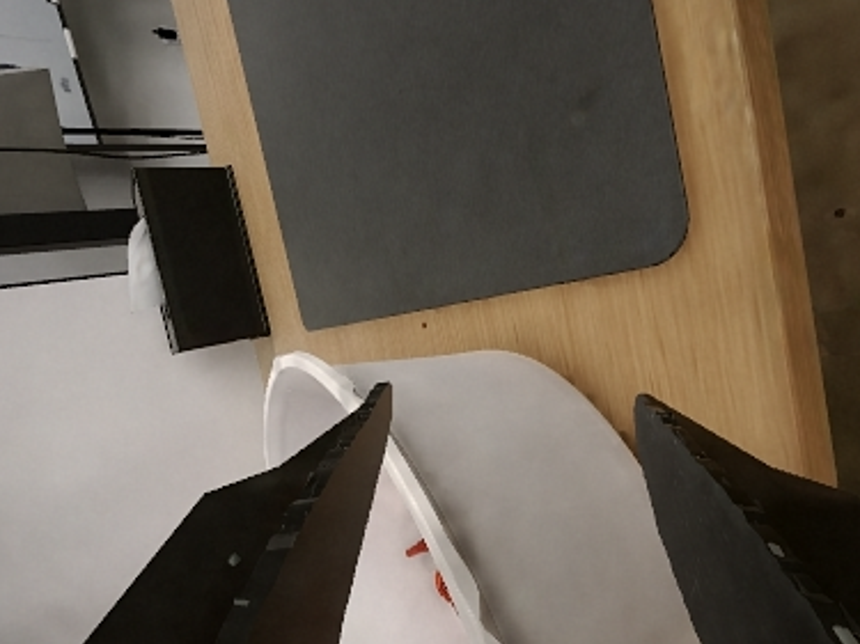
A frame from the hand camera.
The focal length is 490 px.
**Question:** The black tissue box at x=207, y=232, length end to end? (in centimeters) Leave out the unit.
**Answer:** 20.0

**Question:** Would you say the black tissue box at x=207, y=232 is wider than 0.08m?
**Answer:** yes

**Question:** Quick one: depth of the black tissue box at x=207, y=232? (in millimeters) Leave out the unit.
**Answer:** 544

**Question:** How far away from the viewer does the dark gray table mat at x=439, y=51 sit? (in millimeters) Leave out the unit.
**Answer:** 219

